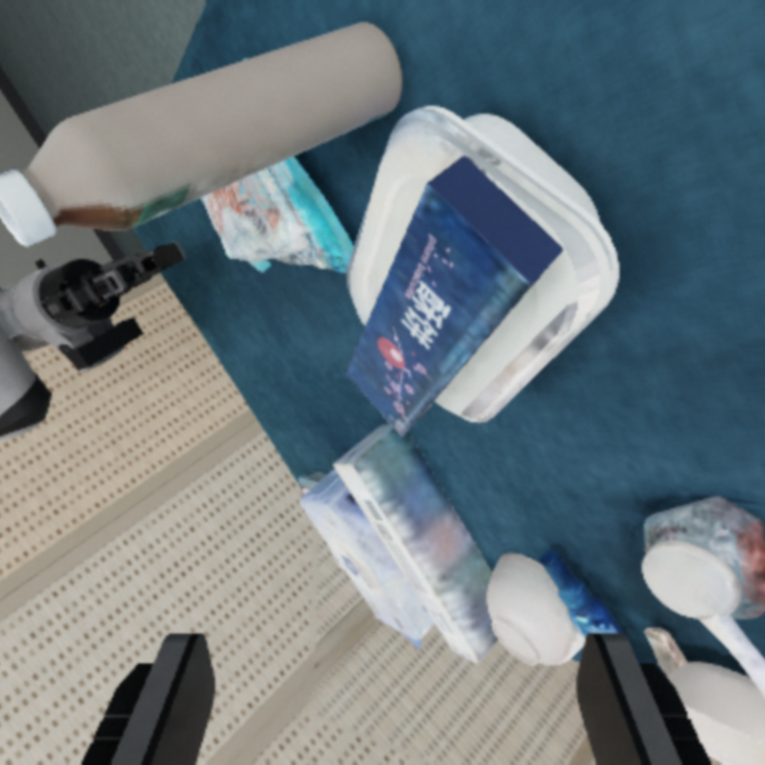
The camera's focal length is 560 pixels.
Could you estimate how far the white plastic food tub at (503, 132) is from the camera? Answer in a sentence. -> I'd say 0.288 metres.
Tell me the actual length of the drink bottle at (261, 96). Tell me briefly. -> Looks like 0.207 metres.
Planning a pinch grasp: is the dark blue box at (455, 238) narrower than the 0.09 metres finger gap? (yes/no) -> Yes
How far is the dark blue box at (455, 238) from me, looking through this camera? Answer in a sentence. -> It's 0.229 metres away.
